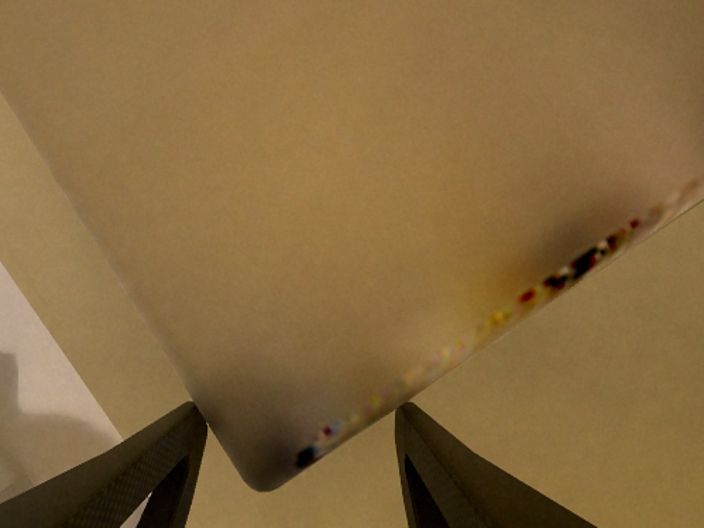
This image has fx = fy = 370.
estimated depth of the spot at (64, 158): 9.4 cm.
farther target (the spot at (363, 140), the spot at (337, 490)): The spot at (337, 490).
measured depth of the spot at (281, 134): 9.9 cm.
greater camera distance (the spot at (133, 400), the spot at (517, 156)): The spot at (133, 400).
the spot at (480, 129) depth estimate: 10.3 cm.
